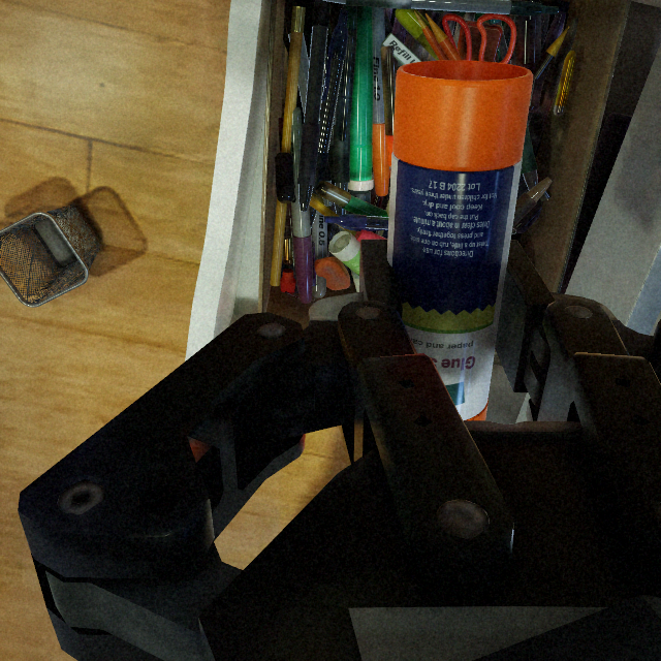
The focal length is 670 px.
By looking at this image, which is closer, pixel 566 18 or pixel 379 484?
pixel 379 484

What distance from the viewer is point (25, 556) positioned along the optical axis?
1151mm

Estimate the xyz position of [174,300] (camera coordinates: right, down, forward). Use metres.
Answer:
(-0.219, -0.043, 0.940)

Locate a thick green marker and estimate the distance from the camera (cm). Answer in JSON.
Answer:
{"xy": [360, 92], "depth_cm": 44.6}

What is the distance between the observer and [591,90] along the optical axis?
41.4 centimetres

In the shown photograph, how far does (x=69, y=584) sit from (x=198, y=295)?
34.8 cm

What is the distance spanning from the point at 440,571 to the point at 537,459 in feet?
0.095

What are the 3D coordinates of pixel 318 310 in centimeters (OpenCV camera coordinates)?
(-0.2, -0.4, 14.0)

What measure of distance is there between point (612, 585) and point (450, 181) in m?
0.082

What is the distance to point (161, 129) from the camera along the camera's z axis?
840 mm

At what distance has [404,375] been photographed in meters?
0.102

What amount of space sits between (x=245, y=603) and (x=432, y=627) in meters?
0.021

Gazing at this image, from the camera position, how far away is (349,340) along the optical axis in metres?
0.118

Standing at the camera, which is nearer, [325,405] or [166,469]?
[166,469]

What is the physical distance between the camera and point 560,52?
452mm

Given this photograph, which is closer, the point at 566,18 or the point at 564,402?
the point at 564,402

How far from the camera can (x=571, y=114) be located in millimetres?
444

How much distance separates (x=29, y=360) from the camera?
985 mm

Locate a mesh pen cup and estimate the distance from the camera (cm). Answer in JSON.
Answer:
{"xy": [64, 247], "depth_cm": 90.6}
